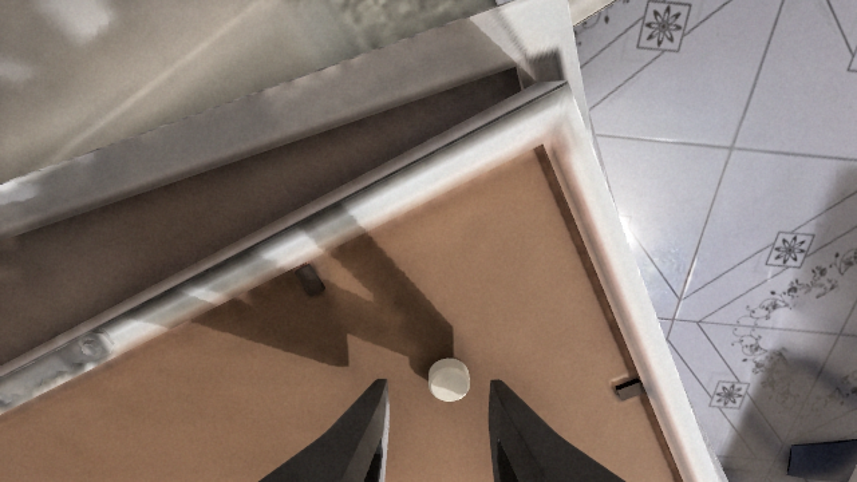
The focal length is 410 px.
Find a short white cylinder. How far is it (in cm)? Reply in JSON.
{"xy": [450, 384], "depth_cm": 11.4}
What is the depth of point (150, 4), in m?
0.134
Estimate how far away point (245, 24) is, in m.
0.138
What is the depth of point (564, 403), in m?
0.123
